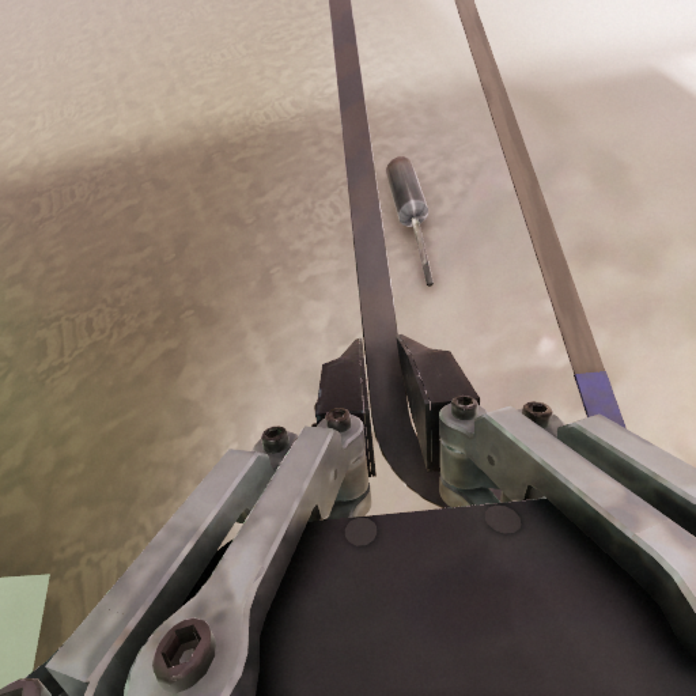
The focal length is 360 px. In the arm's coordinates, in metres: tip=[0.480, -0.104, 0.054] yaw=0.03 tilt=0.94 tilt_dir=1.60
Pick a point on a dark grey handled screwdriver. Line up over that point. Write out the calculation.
Dark grey handled screwdriver: pixel (407, 189)
Spot straight below the gripper: (380, 431)
Offset right in the image ≈ 0.048 m
Offset up in the image ≈ 0.212 m
Image right, in the arm's axes = (cos(yaw), sin(yaw)) = (cos(0.03), sin(0.03)) = (1.000, 0.030)
Image up, in the arm's axes = (-sin(yaw), cos(yaw)) = (-0.030, 1.000)
Move = offset right * image right + offset up * image up = 0.048 * (1.000, 0.030) + 0.212 * (-0.030, 1.000) = (0.042, 0.213) m
New position = tip + move = (0.480, -0.104) + (0.042, 0.213) = (0.522, 0.109) m
Distance to move = sqrt(0.042^2 + 0.213^2) = 0.217 m
Lined up already (within 0.02 m)? 0.217 >= 0.02, so no
